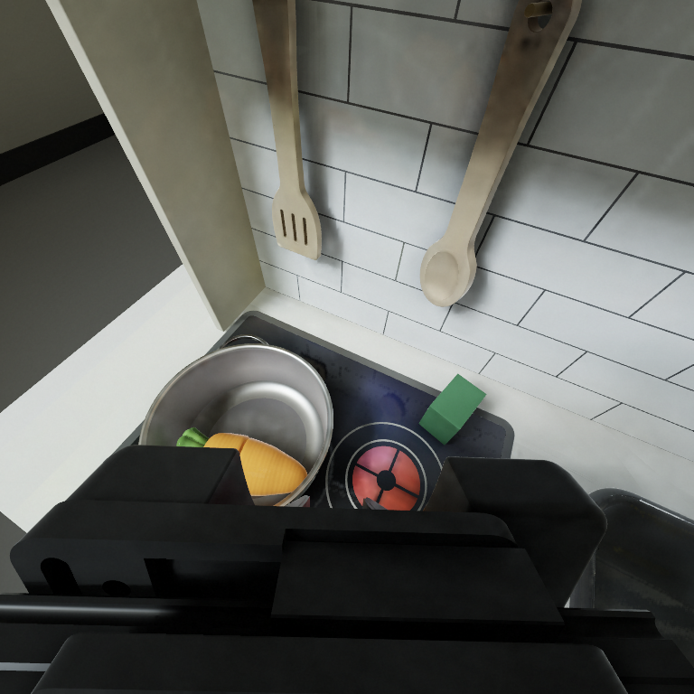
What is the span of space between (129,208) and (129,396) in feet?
4.87

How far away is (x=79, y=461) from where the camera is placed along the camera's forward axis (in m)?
0.23

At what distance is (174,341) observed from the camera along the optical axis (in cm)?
30.1

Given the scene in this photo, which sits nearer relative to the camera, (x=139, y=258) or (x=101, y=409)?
(x=101, y=409)

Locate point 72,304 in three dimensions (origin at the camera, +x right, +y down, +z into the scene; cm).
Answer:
(-92.5, -14.5, 103.8)

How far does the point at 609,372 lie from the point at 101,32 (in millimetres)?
353

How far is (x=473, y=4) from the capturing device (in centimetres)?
12.5

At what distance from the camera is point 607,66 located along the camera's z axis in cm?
12.1

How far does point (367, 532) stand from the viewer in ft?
0.12

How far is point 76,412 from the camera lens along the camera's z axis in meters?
0.26

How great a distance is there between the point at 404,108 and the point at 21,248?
5.461 ft

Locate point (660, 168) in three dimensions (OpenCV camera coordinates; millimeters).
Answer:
(137, -78, 135)

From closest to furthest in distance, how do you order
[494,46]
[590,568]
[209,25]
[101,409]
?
[494,46] < [209,25] < [590,568] < [101,409]

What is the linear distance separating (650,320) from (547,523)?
212 millimetres

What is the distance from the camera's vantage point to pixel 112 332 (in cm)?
30.4

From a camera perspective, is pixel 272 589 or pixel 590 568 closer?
pixel 272 589

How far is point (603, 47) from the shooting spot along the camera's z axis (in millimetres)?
118
